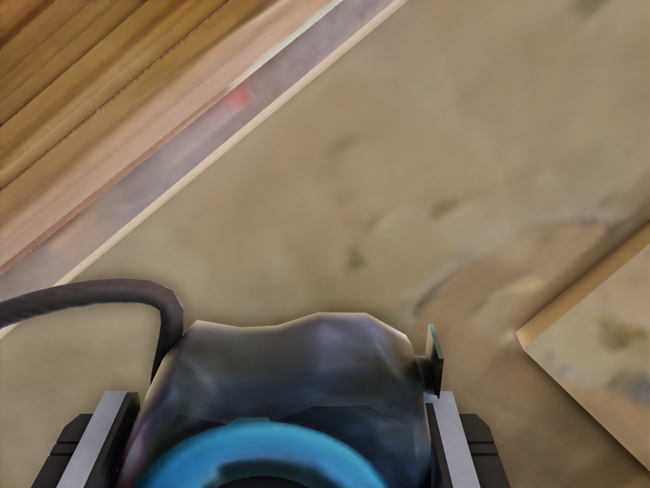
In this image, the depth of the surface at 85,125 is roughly 88.3 cm.
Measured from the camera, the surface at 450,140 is 17.4 cm away.
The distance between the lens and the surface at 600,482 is 20.7 cm.
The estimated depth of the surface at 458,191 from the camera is 17.9 cm.
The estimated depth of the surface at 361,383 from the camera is 14.2 cm.
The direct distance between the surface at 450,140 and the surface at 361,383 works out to 6.3 cm.
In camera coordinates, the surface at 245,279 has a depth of 18.7 cm.
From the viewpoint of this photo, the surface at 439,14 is 16.5 cm away.
